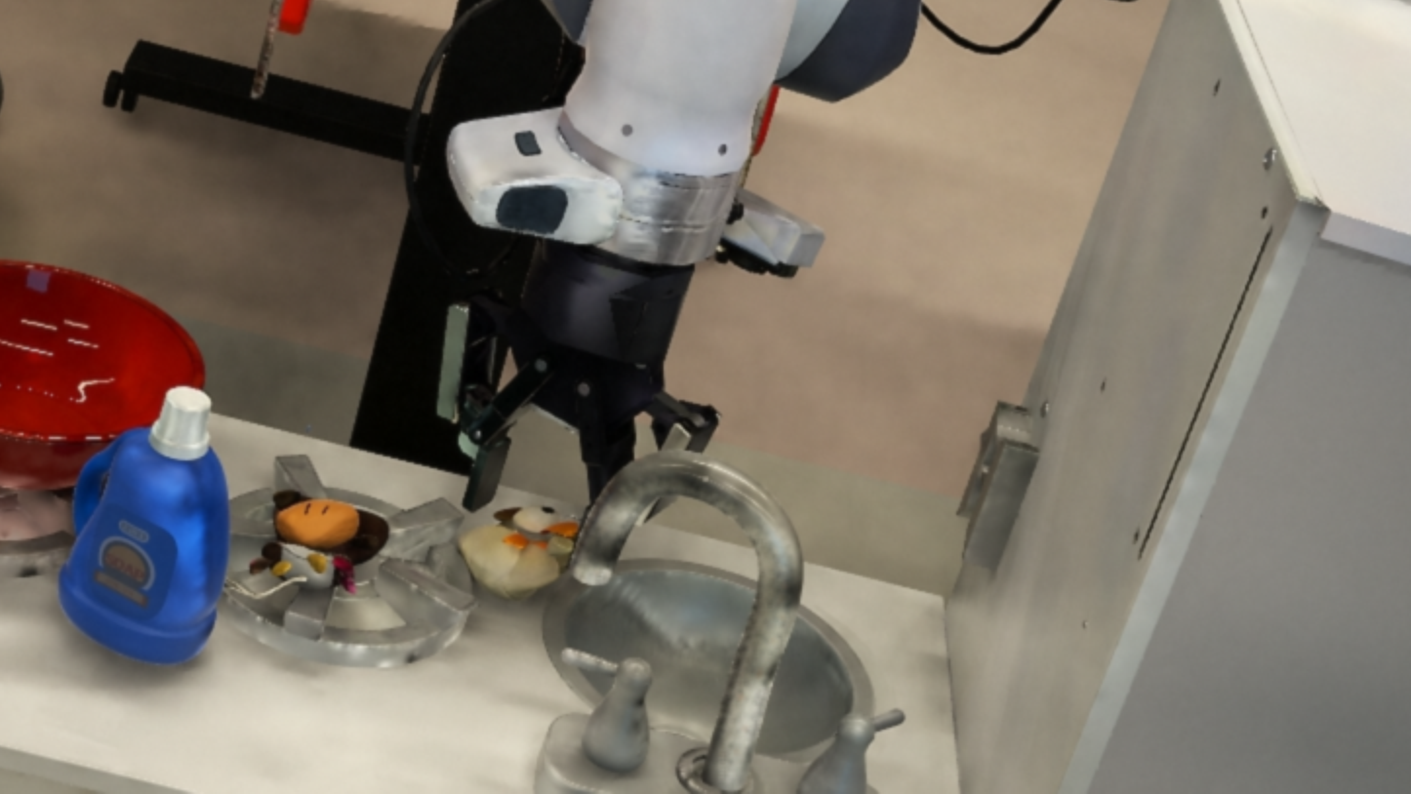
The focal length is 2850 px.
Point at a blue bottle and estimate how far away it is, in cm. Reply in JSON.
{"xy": [162, 525], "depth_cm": 121.8}
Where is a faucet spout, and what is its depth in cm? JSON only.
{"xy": [760, 635], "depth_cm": 121.2}
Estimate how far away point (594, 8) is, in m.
1.271
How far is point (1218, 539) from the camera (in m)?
1.111
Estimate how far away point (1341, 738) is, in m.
1.146
